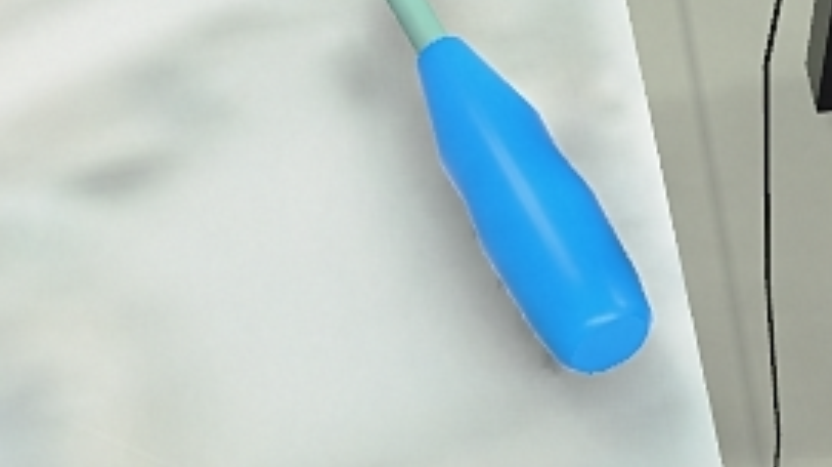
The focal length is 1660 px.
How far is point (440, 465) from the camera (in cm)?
31.8
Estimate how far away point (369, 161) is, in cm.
36.1
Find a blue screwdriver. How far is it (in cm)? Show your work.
Position in the image: (554, 235)
Opposite edges: (460, 197), (555, 143)
Apparent size = sqrt((555 - 460)**2 + (197 - 143)**2) = 109 px
Real size ~ 2.2 cm
Distance = focal length * real size / apparent size = 1660 * 2.2 / 109 = 33.5 cm
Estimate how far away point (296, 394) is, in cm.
33.0
